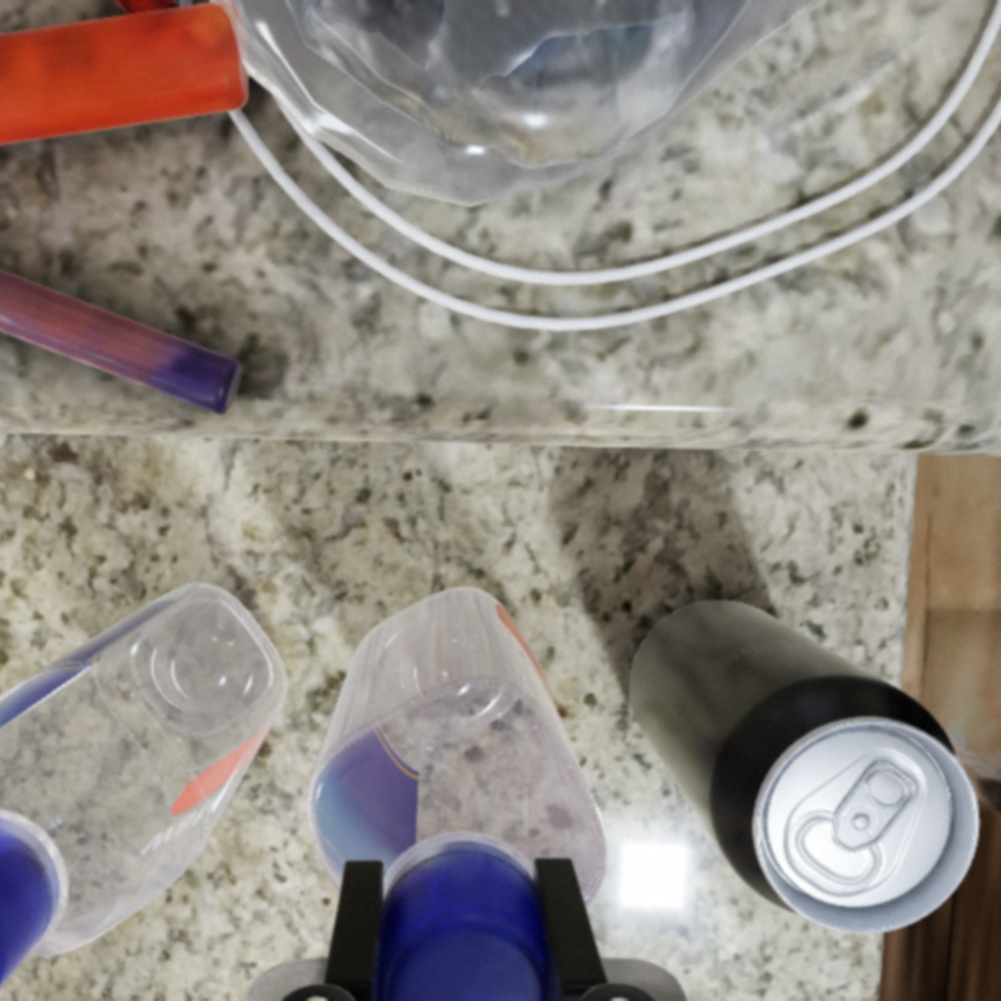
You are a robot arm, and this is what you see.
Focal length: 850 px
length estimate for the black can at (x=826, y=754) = 116 millimeters
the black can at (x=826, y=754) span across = 63 millimeters
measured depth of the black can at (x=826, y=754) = 209 millimeters
